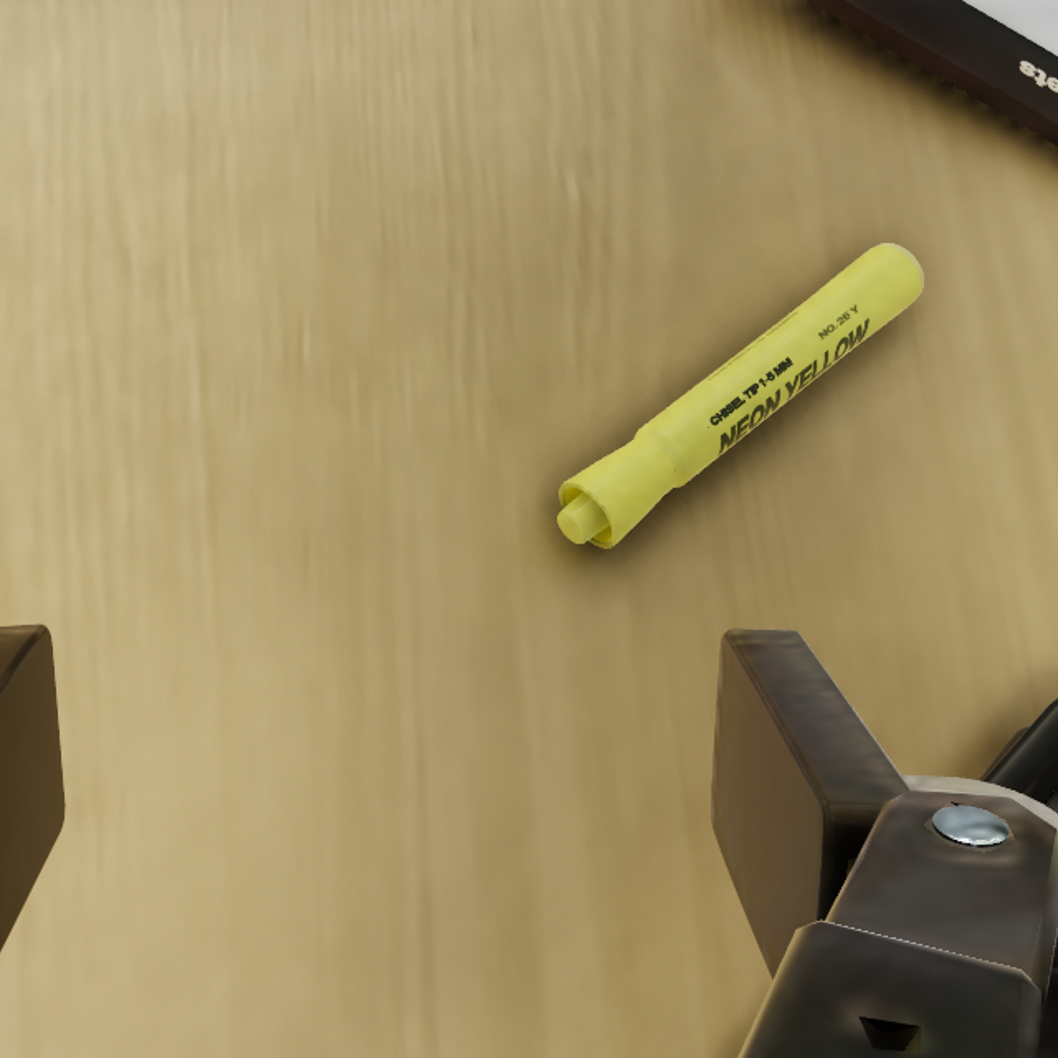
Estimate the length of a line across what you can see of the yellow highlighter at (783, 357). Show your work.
Real span ~ 1.7 cm
Edges: (763, 333), (806, 386)
Span in the image = sqrt((806 - 763)**2 + (386 - 333)**2) = 68 px
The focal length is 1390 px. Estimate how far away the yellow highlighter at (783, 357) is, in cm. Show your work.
Distance from the camera = focal length * real span / span in the image = 1390 * 1.7 / 68 = 34.8 cm
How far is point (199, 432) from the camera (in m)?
0.320
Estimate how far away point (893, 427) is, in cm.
36.1
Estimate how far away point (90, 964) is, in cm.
28.1
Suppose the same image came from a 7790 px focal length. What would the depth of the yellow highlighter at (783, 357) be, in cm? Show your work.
Distance from the camera = focal length * real span / span in the image = 7790 * 1.7 / 68 = 194.8 cm
